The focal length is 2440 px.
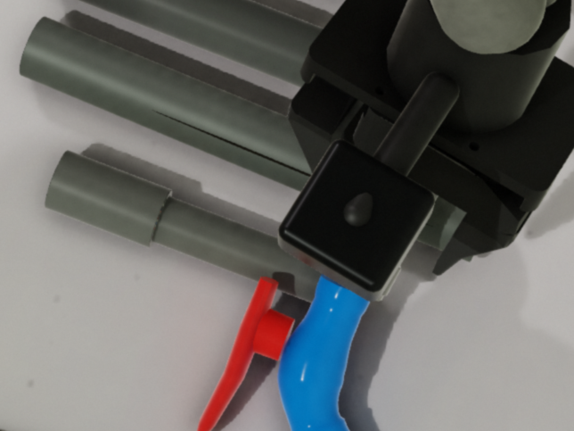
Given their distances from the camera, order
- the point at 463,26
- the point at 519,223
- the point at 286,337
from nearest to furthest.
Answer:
the point at 463,26 < the point at 519,223 < the point at 286,337

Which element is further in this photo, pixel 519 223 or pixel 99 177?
pixel 99 177

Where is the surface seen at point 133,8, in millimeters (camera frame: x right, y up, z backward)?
(-66, 89, -1050)

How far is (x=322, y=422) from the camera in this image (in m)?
1.01

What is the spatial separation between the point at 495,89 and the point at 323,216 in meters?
0.08

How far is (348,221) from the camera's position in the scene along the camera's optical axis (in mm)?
846

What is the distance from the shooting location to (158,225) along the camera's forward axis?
40.61 inches

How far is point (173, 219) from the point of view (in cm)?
103.1

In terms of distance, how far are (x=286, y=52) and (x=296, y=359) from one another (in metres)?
0.13

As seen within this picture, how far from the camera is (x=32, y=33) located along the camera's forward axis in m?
1.04

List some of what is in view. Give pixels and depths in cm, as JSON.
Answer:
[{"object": "short gray pipe", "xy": [173, 221], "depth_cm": 103.1}, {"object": "blue valve", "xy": [317, 411], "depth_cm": 101.0}]

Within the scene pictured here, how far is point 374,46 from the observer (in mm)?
909

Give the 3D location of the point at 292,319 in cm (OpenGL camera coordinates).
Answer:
(0.2, -4.3, -101.8)

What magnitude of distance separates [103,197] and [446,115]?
0.681 ft

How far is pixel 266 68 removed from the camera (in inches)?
41.26

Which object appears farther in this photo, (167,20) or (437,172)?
(167,20)

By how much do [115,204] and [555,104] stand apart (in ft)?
0.69

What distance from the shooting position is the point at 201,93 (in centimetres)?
103.9
